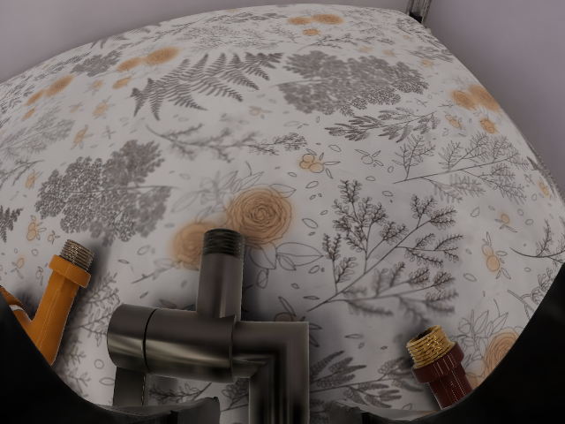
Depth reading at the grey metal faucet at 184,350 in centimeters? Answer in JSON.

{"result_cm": 10.4}

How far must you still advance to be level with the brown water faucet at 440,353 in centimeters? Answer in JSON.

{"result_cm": 1.4}

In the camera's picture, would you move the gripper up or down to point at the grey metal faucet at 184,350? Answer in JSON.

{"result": "up"}

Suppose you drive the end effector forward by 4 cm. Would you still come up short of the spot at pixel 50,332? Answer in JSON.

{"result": false}

